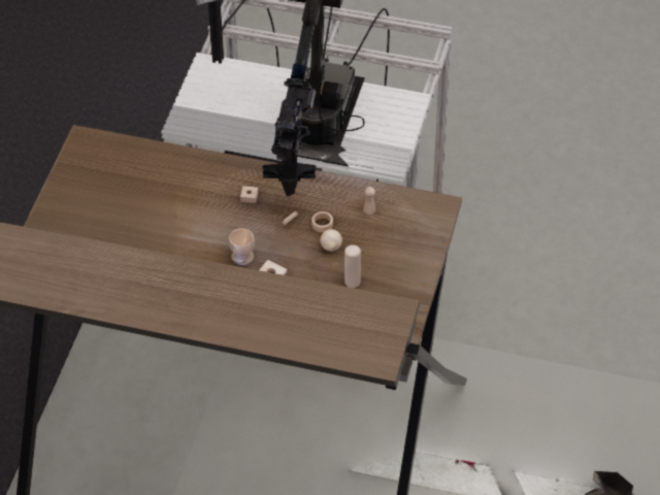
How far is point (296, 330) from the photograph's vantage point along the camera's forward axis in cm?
336.6

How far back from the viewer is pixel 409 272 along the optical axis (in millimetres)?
3627

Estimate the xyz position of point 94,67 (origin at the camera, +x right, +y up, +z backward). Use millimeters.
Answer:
(-614, 469, -5030)

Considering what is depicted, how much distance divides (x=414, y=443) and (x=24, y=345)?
109.7 cm

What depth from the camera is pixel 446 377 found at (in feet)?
12.805

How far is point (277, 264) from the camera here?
3.643 metres

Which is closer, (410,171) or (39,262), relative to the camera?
(39,262)

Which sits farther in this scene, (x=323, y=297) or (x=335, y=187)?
(x=335, y=187)

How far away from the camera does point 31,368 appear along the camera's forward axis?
390.8 centimetres

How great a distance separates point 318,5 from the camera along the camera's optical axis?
357.8 cm

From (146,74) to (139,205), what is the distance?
1.324 metres

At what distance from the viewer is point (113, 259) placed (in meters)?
3.476

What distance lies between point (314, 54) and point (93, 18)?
5.153ft

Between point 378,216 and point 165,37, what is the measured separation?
1559mm

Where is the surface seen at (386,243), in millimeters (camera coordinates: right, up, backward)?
(107, 7, -3675)

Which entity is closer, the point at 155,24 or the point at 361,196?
the point at 361,196

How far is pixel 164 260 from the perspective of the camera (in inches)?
136.75
